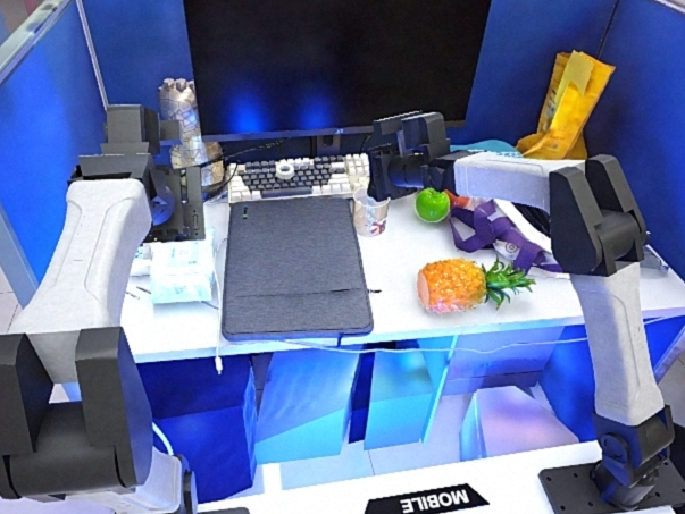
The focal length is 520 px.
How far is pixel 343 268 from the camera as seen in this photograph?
1.044 metres

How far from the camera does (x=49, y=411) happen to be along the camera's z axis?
0.351 meters

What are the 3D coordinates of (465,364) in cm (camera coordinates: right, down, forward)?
(36.9, 32.6, 157.5)

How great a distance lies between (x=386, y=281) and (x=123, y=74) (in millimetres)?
758

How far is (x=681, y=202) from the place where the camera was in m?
1.097

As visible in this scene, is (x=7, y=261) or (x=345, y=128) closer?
(x=7, y=261)

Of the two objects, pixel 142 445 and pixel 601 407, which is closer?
pixel 142 445

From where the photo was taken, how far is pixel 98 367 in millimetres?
319

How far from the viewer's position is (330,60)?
106.4 cm

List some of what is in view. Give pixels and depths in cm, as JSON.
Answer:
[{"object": "gray bag", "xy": [314, 261], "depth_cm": 106.2}, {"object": "yellow bag", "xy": [561, 126], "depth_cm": 124.4}, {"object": "black monitor", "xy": [315, 50], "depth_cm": 104.4}]

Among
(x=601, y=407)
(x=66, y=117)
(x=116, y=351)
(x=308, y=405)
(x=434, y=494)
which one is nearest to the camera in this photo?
(x=116, y=351)

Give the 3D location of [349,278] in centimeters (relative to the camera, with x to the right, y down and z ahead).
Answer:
(1.3, 4.3, 102.1)

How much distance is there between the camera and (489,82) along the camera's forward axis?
4.327ft

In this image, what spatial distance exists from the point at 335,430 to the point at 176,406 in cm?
50.2

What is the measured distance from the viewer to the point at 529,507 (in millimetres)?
723

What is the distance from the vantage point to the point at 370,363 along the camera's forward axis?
1.592m

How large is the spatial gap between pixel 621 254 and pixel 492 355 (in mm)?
993

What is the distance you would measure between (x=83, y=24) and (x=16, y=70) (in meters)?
0.380
